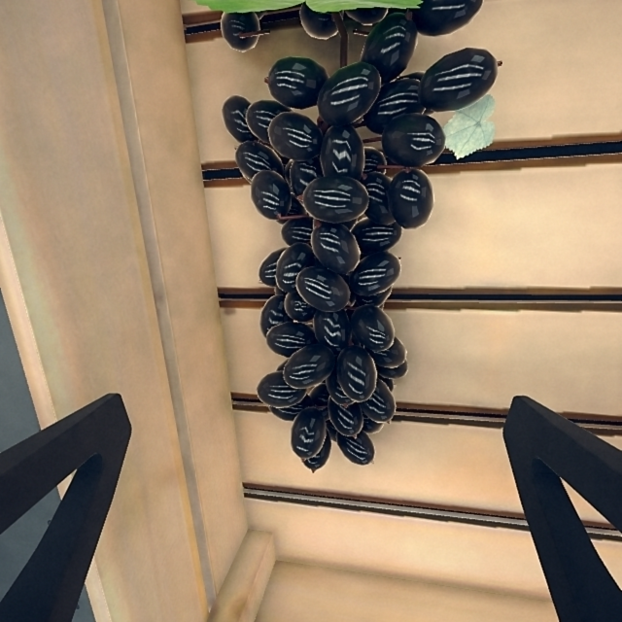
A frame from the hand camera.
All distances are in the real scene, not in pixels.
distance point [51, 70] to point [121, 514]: 16.9 centimeters
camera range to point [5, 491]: 6.9 centimeters
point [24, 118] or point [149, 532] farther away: point [149, 532]
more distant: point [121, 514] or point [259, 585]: point [259, 585]
